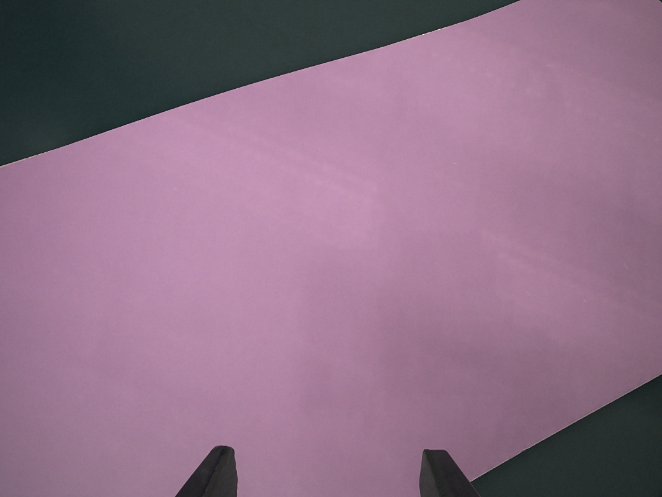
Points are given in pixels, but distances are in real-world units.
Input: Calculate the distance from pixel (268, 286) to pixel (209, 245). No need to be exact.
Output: 4 cm.
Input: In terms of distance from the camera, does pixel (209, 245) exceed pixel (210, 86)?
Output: No.
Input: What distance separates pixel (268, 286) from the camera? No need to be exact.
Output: 21 cm.
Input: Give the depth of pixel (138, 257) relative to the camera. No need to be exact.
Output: 22 cm.
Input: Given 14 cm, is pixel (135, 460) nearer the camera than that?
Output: No.
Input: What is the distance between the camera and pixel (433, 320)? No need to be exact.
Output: 21 cm.
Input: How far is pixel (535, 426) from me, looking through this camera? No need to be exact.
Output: 20 cm.
